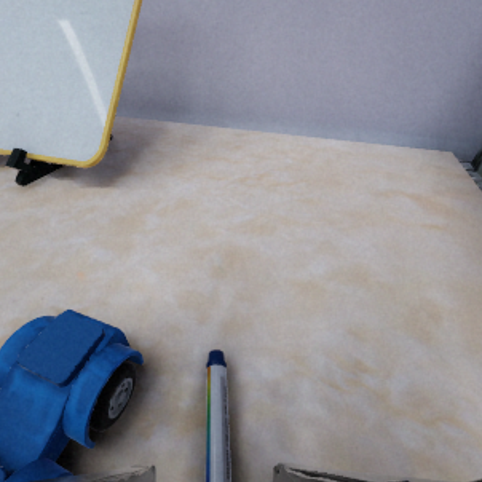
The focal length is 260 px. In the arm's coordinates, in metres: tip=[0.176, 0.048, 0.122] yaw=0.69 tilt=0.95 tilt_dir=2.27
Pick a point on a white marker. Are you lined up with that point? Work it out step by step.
White marker: pixel (219, 380)
Going straight down, the gripper lands at: (217, 479)
Gap right in the picture ≈ 0.002 m
Gap up in the picture ≈ 0.035 m
Picture right, in the arm's axes = (cos(yaw), sin(yaw)) = (cos(0.69), sin(0.69)) = (0.771, 0.637)
Picture up, in the arm's axes = (-sin(yaw), cos(yaw)) = (-0.637, 0.771)
Move = gap right · picture right + gap up · picture up = 0.002 · (0.771, 0.637) + 0.035 · (-0.637, 0.771) = (-0.021, 0.028) m
Goal = tip + move = (0.176, 0.048) + (-0.021, 0.028) = (0.155, 0.076) m
Distance to move = √((-0.021)² + 0.028²) = 0.035 m
Lined up (within 0.02 m)? 0.035 ≥ 0.02, so no
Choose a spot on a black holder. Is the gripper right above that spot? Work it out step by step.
Black holder: pixel (35, 169)
Going straight down, the gripper lands at: (217, 479)
Gap right in the picture ≈ -0.210 m
Gap up in the picture ≈ 0.273 m
Picture right, in the arm's axes = (cos(yaw), sin(yaw)) = (cos(0.69), sin(0.69)) = (0.771, 0.637)
Picture up, in the arm's axes = (-sin(yaw), cos(yaw)) = (-0.637, 0.771)
Move = gap right · picture right + gap up · picture up = -0.210 · (0.771, 0.637) + 0.273 · (-0.637, 0.771) = (-0.336, 0.077) m
Goal = tip + move = (0.176, 0.048) + (-0.336, 0.077) = (-0.160, 0.125) m
Distance to move = √((-0.336)² + 0.077²) = 0.345 m
Lined up (within 0.02 m)? 0.345 ≥ 0.02, so no
